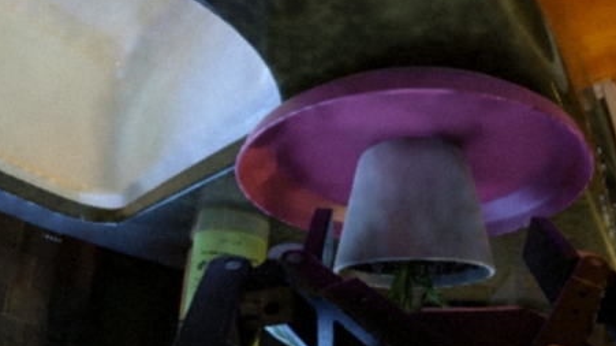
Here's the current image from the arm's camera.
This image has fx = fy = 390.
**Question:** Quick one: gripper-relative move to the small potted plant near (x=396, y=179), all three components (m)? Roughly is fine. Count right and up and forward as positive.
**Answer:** -0.01, 0.02, 0.01

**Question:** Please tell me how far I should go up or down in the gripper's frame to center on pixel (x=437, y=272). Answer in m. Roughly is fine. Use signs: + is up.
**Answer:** -0.04

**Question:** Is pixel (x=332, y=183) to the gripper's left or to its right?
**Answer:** left

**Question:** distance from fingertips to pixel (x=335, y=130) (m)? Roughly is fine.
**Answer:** 0.06

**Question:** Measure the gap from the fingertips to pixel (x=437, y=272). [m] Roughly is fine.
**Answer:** 0.05

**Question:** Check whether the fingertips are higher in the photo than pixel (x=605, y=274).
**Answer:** yes

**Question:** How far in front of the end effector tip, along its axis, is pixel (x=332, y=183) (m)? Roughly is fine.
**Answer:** 0.07

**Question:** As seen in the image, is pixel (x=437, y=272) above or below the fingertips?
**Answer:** below

